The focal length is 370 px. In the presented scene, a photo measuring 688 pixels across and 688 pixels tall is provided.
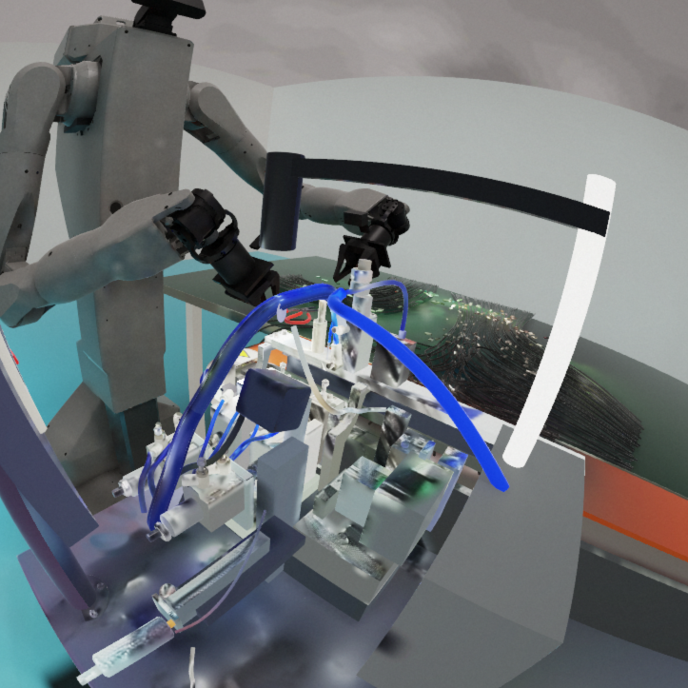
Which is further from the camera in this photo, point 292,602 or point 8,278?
point 8,278

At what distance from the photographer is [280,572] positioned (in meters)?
0.385

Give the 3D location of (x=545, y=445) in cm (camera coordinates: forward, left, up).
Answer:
(34.5, -21.7, -10.3)

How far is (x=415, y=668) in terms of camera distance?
0.713ft

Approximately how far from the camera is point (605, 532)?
350 millimetres

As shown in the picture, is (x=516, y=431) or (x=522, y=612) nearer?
(x=522, y=612)

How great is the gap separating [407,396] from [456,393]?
0.209 meters

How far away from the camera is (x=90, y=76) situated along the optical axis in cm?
46.9

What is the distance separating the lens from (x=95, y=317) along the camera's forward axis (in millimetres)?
682

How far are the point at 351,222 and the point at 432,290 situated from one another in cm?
74.6

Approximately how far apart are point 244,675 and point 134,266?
0.546 meters

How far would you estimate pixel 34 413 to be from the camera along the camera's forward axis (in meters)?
0.139

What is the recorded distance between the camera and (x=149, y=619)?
285mm

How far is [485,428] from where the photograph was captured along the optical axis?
38.3 centimetres

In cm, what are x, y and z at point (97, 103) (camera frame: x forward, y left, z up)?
(50.2, 46.2, 48.7)

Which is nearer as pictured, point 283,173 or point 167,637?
point 167,637

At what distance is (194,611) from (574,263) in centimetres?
39.0
